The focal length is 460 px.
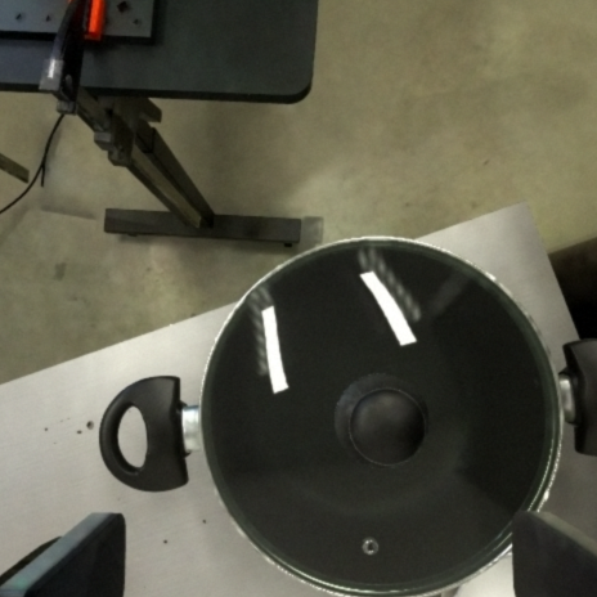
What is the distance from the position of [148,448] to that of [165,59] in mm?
324

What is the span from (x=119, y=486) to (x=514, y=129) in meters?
1.42

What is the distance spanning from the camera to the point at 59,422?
42.6cm

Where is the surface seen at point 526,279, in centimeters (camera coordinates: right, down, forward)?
(20.9, -1.6, 43.2)

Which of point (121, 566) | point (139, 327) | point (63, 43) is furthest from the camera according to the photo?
point (139, 327)

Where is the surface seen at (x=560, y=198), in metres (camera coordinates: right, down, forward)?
(0.753, -0.284, 1.370)

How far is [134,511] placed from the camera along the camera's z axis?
417 millimetres

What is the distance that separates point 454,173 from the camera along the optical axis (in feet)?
4.53

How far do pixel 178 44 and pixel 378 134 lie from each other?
1075 mm

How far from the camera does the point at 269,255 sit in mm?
1367

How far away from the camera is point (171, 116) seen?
4.633 feet

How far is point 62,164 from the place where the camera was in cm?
140.4

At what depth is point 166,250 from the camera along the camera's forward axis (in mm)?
1373

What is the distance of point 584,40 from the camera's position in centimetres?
141.4

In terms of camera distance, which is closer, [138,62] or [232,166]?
[138,62]

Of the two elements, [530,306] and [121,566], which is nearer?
[121,566]

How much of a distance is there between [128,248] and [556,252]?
1.15m

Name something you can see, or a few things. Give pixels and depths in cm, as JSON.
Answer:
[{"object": "glass lid", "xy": [372, 444], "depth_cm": 26.6}, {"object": "black pot", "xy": [593, 360], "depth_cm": 31.9}]
